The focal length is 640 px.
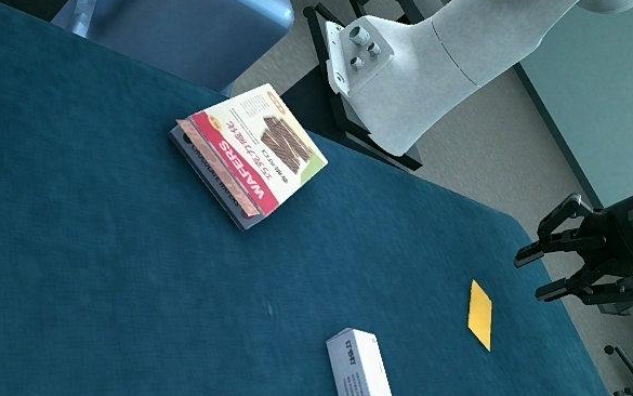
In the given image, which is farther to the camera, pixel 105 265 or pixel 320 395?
pixel 320 395

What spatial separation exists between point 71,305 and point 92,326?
0.056 ft

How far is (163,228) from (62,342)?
0.126 meters

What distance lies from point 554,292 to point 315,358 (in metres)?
0.351

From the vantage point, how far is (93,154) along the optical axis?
450mm

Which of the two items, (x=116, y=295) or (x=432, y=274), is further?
(x=432, y=274)

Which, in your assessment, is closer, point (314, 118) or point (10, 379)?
point (10, 379)

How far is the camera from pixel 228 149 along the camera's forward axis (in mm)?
525

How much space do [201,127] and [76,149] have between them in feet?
0.348

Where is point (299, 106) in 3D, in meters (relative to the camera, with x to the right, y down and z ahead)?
(-0.024, -0.126, 0.877)

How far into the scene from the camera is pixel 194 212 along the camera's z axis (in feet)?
1.636

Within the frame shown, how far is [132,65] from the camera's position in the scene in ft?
1.764

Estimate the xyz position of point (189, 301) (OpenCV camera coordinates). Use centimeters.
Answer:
(-8.9, 7.2, 44.6)

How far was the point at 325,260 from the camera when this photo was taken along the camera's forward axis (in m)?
0.605

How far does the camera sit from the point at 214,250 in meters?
0.494

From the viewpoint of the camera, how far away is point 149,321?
1.348ft

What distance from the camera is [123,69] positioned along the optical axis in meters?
0.526
